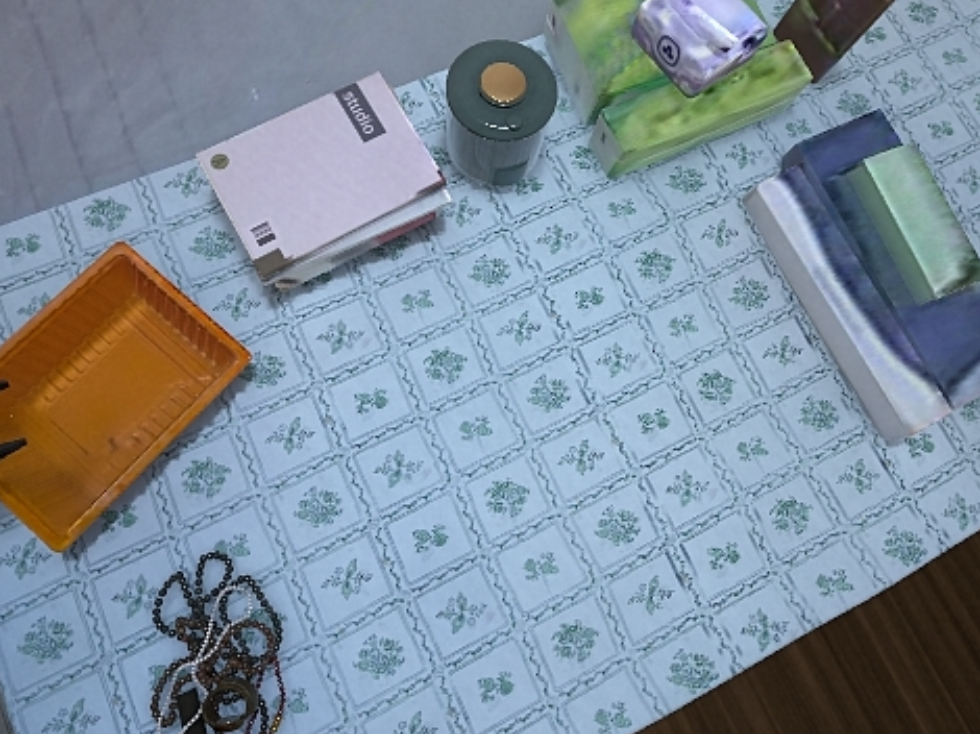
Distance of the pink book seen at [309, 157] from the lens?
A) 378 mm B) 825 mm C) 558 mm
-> B)
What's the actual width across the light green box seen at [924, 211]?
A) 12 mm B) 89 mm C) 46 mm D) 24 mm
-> B)
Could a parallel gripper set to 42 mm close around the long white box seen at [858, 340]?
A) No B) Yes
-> A)
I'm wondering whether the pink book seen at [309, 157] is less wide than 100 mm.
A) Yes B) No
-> B)
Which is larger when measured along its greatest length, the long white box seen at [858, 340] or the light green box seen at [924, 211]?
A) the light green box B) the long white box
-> B)
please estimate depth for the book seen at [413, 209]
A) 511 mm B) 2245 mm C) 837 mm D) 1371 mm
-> C)
